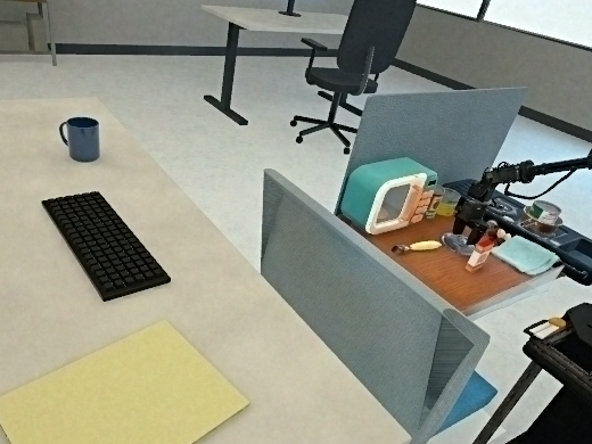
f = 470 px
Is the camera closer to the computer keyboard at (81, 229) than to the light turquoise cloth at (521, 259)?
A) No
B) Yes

B)

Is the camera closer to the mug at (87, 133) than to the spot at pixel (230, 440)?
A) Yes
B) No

B)

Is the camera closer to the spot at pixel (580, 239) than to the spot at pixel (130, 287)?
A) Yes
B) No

B)

